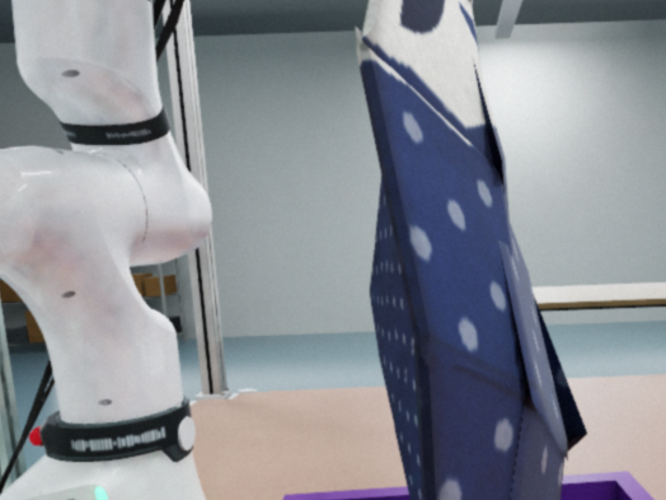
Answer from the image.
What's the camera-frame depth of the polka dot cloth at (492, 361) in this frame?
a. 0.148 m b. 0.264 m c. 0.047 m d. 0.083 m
a. 0.148 m
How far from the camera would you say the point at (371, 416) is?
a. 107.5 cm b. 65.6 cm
a. 107.5 cm
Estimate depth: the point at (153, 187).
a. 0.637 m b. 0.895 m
a. 0.637 m
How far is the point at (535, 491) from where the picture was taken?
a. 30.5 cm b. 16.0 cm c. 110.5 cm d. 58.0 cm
b. 16.0 cm
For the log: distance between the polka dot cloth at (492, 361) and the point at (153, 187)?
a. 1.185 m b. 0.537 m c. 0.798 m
b. 0.537 m
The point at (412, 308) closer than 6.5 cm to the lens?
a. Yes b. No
b. No
